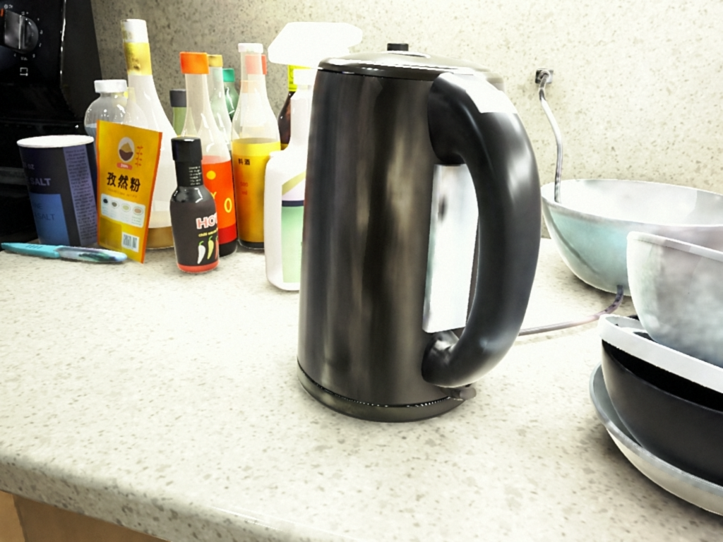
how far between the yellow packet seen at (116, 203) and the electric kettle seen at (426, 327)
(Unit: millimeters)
507
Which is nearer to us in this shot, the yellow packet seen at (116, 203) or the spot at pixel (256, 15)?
yellow packet seen at (116, 203)
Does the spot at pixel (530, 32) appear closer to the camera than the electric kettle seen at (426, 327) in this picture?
nope
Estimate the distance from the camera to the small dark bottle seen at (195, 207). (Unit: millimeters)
610
